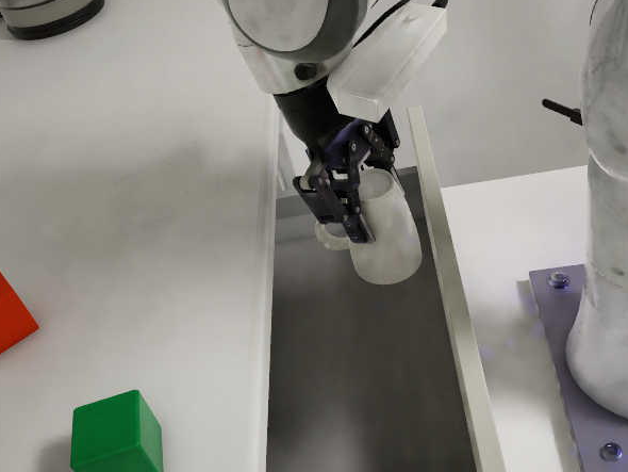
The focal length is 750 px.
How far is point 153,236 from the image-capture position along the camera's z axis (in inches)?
29.53

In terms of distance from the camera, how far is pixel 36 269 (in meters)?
0.752

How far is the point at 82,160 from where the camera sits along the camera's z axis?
0.889 m

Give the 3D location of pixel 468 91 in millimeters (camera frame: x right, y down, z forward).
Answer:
(337, -315, 1616)

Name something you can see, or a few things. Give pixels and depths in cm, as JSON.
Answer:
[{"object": "white cup", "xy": [378, 194], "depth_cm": 68.7}]

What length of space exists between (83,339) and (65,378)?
4.2 cm

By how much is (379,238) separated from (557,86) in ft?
3.519

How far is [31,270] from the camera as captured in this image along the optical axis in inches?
29.64

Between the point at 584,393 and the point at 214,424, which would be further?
the point at 584,393

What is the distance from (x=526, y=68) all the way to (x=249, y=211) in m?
1.037

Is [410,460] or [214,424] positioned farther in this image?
[410,460]

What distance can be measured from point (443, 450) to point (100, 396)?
1.076 ft

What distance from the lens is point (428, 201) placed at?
0.793m

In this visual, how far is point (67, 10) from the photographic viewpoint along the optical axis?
1.174m

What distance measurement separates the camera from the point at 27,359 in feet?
2.163

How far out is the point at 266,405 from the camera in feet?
1.929

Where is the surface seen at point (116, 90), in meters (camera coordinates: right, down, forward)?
(-0.265, -0.196, 1.004)

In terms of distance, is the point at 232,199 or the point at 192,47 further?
the point at 192,47
